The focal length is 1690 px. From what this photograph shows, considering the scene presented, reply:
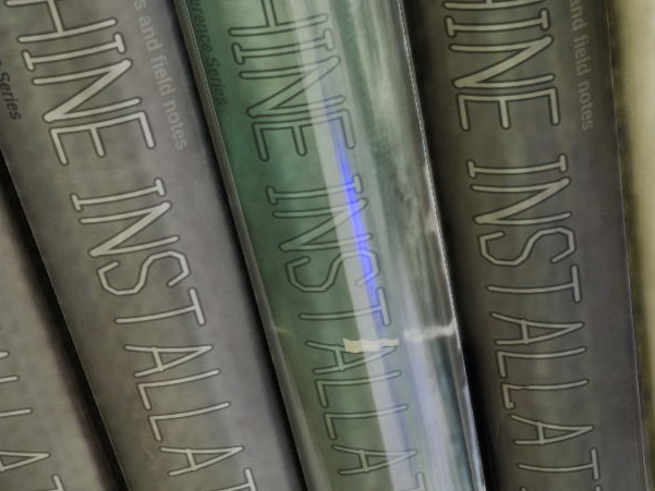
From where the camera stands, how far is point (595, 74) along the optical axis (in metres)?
0.332

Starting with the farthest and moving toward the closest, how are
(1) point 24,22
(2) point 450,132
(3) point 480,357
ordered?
1. (3) point 480,357
2. (2) point 450,132
3. (1) point 24,22

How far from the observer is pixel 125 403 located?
0.382 metres

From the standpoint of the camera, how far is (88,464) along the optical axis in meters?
0.396

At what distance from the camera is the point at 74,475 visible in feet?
1.305

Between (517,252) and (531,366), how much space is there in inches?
1.32

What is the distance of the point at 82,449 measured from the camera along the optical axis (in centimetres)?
39.3

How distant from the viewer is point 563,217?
350 millimetres

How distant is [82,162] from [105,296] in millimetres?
36

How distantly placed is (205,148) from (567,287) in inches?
3.29

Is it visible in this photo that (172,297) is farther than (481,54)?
Yes

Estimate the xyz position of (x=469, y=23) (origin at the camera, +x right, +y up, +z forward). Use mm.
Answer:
(27, 42, 321)

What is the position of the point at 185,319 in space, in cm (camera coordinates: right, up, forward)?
(-3.1, -1.6, 36.5)

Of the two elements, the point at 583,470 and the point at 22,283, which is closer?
the point at 22,283

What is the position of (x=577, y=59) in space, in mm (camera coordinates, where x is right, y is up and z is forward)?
(48, 36, 327)

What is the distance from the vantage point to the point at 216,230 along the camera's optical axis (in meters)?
0.354

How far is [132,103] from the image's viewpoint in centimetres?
33.0

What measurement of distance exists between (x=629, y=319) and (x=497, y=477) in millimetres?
57

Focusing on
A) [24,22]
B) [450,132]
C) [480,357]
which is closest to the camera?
[24,22]

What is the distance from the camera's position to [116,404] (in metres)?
0.383

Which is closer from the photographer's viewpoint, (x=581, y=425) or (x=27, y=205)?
(x=27, y=205)

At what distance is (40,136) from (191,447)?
9.1 centimetres

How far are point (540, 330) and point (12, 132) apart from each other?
121mm
